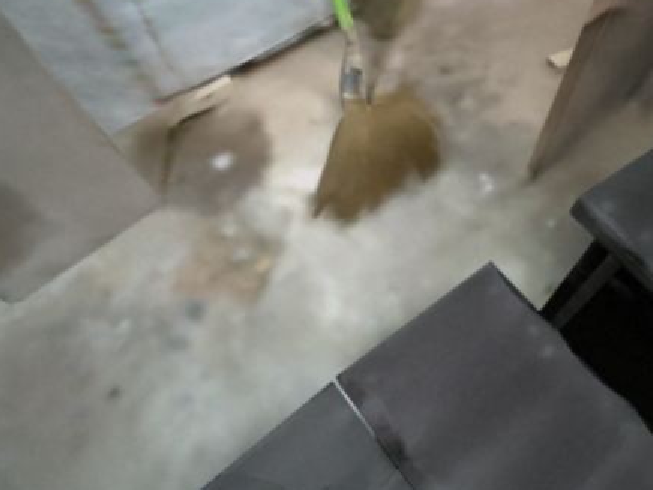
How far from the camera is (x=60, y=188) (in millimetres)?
767

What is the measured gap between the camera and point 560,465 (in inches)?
9.53

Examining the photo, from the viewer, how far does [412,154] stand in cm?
85.6

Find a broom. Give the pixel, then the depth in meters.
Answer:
[374, 137], 0.859 meters

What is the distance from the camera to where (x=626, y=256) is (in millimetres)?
301

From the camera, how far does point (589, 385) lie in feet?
0.878

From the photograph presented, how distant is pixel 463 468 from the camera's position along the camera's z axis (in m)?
0.255

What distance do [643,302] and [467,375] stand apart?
0.345 m

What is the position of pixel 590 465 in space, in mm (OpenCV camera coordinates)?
(151, 126, 242)

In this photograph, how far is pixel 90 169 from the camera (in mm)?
777

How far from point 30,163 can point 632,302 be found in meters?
0.842

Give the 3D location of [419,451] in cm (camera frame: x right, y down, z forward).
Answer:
(5.4, 11.8, 25.4)

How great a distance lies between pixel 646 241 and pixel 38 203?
2.677 ft

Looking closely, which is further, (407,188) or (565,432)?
(407,188)

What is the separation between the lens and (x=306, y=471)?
0.260 meters

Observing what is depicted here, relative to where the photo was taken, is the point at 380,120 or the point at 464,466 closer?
the point at 464,466

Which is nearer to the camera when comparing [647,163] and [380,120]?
[647,163]

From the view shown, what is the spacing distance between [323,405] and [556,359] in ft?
0.494
